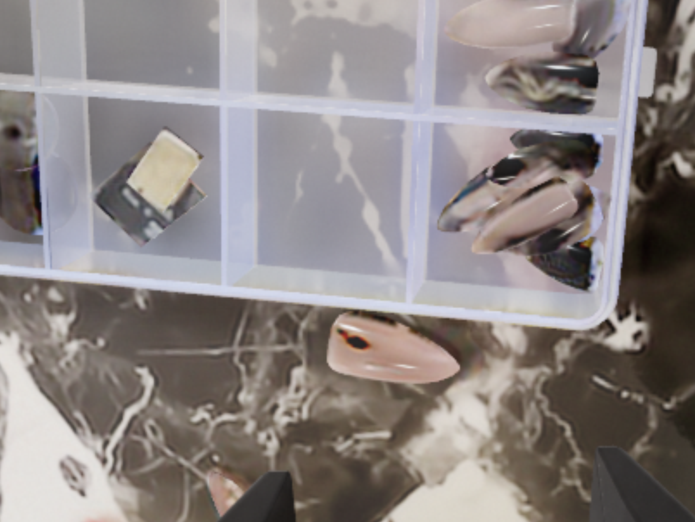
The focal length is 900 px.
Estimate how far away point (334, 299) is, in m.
0.156
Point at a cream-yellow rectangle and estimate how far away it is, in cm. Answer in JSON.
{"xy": [165, 171], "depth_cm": 16.6}
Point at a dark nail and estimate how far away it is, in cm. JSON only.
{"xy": [559, 263], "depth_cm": 16.2}
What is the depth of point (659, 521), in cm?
8.5
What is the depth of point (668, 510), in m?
0.088
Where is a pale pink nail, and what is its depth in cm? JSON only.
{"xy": [412, 362], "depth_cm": 17.2}
